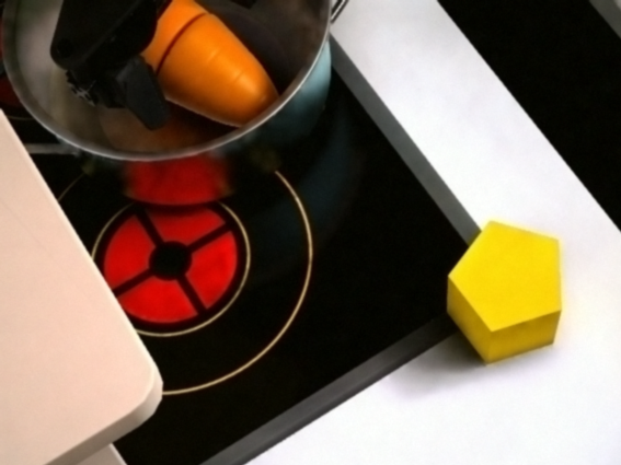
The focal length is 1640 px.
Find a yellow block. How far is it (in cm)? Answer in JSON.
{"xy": [508, 275], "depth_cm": 55.6}
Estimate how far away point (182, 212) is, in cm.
62.5
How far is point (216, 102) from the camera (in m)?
0.612
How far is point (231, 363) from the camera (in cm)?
59.8
